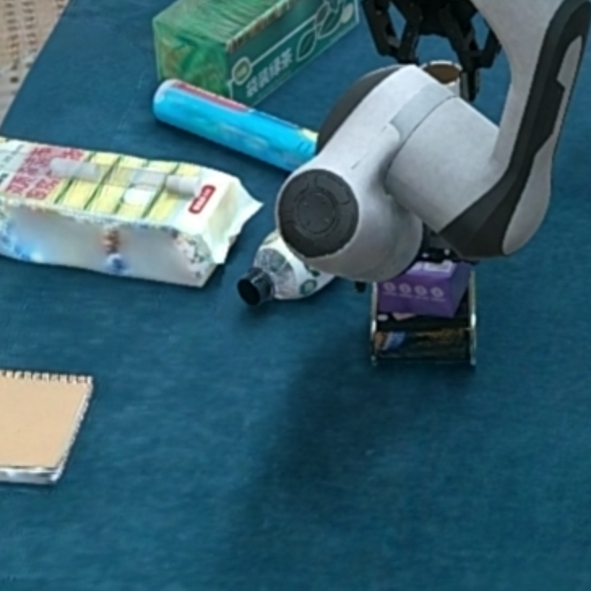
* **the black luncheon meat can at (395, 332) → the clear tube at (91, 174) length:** 0.36m.
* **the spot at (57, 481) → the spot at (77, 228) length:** 0.34m.
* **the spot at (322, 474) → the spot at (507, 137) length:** 0.42m.
